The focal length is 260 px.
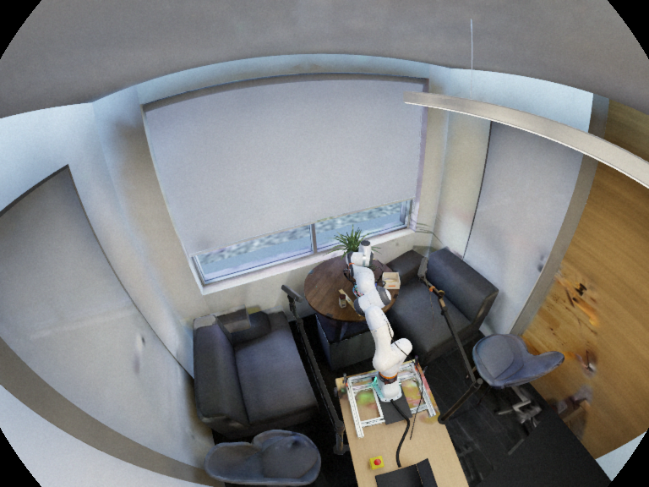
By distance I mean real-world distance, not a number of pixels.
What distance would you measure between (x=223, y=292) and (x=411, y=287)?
2042 millimetres

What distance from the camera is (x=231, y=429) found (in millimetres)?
1562

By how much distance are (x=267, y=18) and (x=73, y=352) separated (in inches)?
59.61

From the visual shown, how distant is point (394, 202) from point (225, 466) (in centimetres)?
284.9

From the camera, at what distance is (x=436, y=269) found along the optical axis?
2.716 metres

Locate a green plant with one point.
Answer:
[352,239]

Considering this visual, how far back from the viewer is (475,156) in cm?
217.6

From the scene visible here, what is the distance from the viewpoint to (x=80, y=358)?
2.242 feet

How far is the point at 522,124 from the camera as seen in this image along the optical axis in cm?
49.6

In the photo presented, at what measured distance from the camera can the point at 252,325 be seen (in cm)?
249.3

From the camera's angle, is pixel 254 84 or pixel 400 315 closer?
pixel 254 84

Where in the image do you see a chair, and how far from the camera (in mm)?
[504, 370], 1712 mm

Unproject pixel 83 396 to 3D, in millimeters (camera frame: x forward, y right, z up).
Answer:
(590, -1007, -640)

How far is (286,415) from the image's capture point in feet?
5.630

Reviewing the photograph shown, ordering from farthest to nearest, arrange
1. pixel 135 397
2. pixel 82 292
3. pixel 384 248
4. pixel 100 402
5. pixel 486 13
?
pixel 384 248 → pixel 135 397 → pixel 82 292 → pixel 100 402 → pixel 486 13

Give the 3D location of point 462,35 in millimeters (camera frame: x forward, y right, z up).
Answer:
(737, 595, 894)

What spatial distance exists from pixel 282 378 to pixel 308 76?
2.464 metres

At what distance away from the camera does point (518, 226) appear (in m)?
1.900

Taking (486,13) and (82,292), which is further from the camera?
(82,292)
